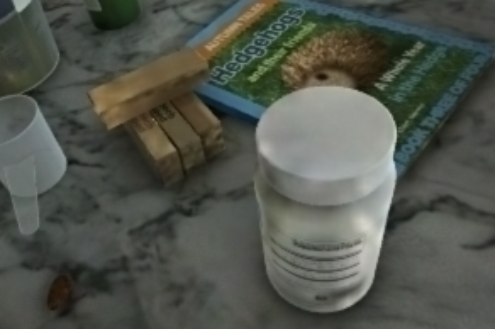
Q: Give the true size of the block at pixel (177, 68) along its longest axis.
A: Roughly 76 millimeters
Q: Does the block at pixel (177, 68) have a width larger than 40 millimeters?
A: Nope
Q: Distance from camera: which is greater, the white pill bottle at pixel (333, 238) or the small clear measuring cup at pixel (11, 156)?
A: The small clear measuring cup
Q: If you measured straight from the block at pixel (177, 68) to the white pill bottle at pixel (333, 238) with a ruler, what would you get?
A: Roughly 167 millimeters
